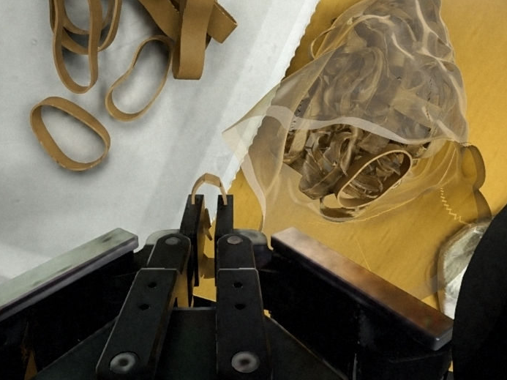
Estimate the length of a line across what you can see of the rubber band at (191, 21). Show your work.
Physical size ≈ 1.4 cm
Opposite edges: (178, 21), (207, 23)
Apparent size = √((207 − 178)² + (23 − 21)²) = 29 px
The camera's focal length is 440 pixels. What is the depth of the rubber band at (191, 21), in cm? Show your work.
Distance = focal length × physical size ÷ apparent size = 440 × 1.4 ÷ 29 = 21.2 cm
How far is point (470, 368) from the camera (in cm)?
1.5
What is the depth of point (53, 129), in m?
0.264
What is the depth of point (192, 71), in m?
0.217
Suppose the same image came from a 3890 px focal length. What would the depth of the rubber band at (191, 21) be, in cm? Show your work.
Distance = focal length × physical size ÷ apparent size = 3890 × 1.4 ÷ 29 = 187.8 cm
